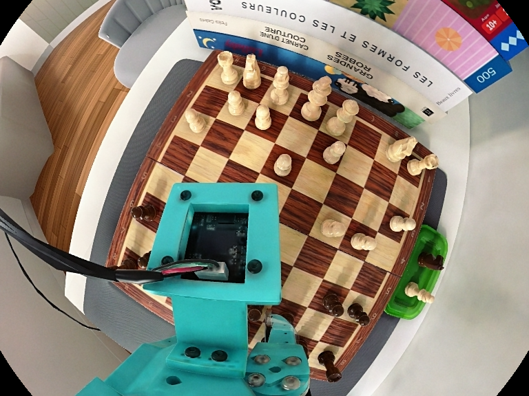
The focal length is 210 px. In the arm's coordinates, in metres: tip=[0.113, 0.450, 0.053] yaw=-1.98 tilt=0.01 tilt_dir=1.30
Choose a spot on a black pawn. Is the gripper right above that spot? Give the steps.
Black pawn: at (353, 313)
Spot straight below the gripper: (259, 293)
Error right in the image ≈ 0.085 m
Error up in the image ≈ -0.022 m
Image right, in the arm's axes = (cos(yaw), sin(yaw)) = (cos(-1.98), sin(-1.98)) = (-0.398, -0.917)
Image up, in the arm's axes = (-sin(yaw), cos(yaw)) = (0.917, -0.398)
Move = error right × image right + error up × image up = 0.085 × (-0.398, -0.917) + (-0.022) × (0.917, -0.398) = (-0.054, -0.069) m
Target = tip + move = (0.113, 0.450) + (-0.054, -0.069) = (0.059, 0.381) m
Distance to move = √((-0.054)² + (-0.069)²) = 0.088 m
Lined up (within 0.02 m)? 0.088 ≥ 0.02, so no
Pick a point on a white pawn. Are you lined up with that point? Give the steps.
White pawn: at (329, 231)
Spot straight below the gripper: (259, 293)
Error right in the image ≈ 0.055 m
Error up in the image ≈ 0.057 m
Image right, in the arm's axes = (cos(yaw), sin(yaw)) = (cos(-1.98), sin(-1.98)) = (-0.398, -0.917)
Image up, in the arm's axes = (-sin(yaw), cos(yaw)) = (0.917, -0.398)
Move = error right × image right + error up × image up = 0.055 × (-0.398, -0.917) + 0.057 × (0.917, -0.398) = (0.030, -0.073) m
Target = tip + move = (0.113, 0.450) + (0.030, -0.073) = (0.143, 0.377) m
Distance to move = √(0.030² + (-0.073)²) = 0.079 m
Lined up (within 0.02 m)? 0.079 ≥ 0.02, so no
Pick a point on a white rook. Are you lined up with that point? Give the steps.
White rook: at (432, 159)
Spot straight below the gripper: (259, 293)
Error right in the image ≈ 0.160 m
Error up in the image ≈ 0.117 m
Image right, in the arm's axes = (cos(yaw), sin(yaw)) = (cos(-1.98), sin(-1.98)) = (-0.398, -0.917)
Image up, in the arm's axes = (-sin(yaw), cos(yaw)) = (0.917, -0.398)
Move = error right × image right + error up × image up = 0.160 × (-0.398, -0.917) + 0.117 × (0.917, -0.398) = (0.044, -0.193) m
Target = tip + move = (0.113, 0.450) + (0.044, -0.193) = (0.157, 0.257) m
Distance to move = √(0.044² + (-0.193)²) = 0.198 m
Lined up (within 0.02 m)? 0.198 ≥ 0.02, so no
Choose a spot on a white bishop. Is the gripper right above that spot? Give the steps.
White bishop: at (281, 98)
Spot straight below the gripper: (259, 293)
Error right in the image ≈ 0.020 m
Error up in the image ≈ 0.173 m
Image right, in the arm's axes = (cos(yaw), sin(yaw)) = (cos(-1.98), sin(-1.98)) = (-0.398, -0.917)
Image up, in the arm's axes = (-sin(yaw), cos(yaw)) = (0.917, -0.398)
Move = error right × image right + error up × image up = 0.020 × (-0.398, -0.917) + 0.173 × (0.917, -0.398) = (0.151, -0.087) m
Target = tip + move = (0.113, 0.450) + (0.151, -0.087) = (0.264, 0.363) m
Distance to move = √(0.151² + (-0.087)²) = 0.174 m
Lined up (within 0.02 m)? 0.174 ≥ 0.02, so no
